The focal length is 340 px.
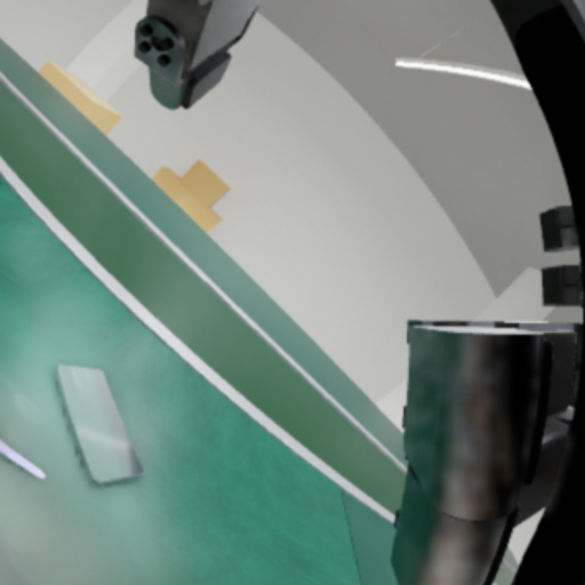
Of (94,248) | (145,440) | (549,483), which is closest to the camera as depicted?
(549,483)

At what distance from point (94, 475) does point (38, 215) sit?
471 mm

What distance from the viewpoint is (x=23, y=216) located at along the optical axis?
17.63 inches

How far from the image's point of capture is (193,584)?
24.1cm

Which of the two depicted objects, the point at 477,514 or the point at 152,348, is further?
the point at 152,348

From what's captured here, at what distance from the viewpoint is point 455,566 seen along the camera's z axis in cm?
3.4

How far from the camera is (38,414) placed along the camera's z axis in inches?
10.10

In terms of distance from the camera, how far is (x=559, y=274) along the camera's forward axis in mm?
149

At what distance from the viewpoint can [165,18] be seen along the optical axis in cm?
6.8

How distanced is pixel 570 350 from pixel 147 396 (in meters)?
0.468

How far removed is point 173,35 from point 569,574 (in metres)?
0.134

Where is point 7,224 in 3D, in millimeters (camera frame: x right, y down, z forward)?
(-442, -122, 397)

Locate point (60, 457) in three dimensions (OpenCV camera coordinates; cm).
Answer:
(-22.2, 15.2, 24.3)

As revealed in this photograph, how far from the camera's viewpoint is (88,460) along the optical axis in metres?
0.261

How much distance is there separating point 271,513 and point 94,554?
0.981 feet

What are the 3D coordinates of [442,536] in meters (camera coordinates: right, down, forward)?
(0.023, 0.035, 0.037)

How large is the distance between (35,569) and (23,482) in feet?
0.259

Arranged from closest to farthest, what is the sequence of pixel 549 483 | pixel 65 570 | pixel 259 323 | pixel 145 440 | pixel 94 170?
pixel 549 483 < pixel 65 570 < pixel 145 440 < pixel 94 170 < pixel 259 323

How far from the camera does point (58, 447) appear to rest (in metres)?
0.250

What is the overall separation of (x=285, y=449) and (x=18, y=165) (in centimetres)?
83.8

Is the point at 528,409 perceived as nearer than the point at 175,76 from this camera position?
Yes

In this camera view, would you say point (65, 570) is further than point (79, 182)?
No

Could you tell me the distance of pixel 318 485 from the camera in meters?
0.615
